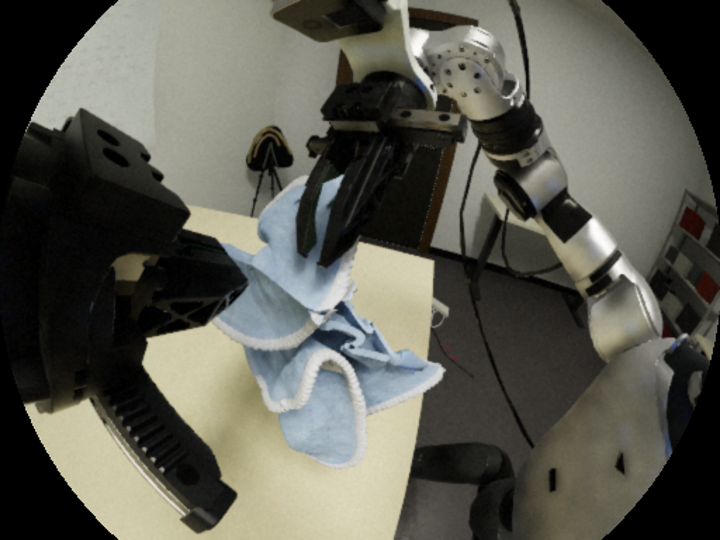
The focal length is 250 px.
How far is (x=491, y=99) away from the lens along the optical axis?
131 mm

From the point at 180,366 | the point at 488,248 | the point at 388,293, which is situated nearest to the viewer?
the point at 180,366

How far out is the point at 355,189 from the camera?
0.381 feet

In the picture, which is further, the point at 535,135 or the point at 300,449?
the point at 300,449

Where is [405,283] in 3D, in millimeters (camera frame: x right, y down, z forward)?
(113, 33, 610)

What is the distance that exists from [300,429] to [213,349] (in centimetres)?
28.8

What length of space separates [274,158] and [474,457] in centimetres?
203.5

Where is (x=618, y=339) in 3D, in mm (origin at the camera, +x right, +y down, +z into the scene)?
(238, 64, 135)

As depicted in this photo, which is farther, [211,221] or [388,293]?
[211,221]

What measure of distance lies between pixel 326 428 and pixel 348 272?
134 millimetres

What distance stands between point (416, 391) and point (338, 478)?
0.648ft

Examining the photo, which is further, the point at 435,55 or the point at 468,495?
the point at 468,495

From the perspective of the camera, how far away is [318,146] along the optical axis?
16.0 cm

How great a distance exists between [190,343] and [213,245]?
0.417 metres

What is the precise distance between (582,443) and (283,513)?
332 millimetres

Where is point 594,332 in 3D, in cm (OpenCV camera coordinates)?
(23.1, 6.2, 16.4)

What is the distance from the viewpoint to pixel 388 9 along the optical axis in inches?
2.83

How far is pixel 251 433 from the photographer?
0.903 feet

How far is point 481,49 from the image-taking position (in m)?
0.102

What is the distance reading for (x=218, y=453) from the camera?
0.779 feet

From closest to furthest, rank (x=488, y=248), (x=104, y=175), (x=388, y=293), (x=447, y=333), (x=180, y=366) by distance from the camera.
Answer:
1. (x=104, y=175)
2. (x=180, y=366)
3. (x=388, y=293)
4. (x=447, y=333)
5. (x=488, y=248)

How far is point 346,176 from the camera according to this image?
11.6cm

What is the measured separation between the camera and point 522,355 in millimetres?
1395
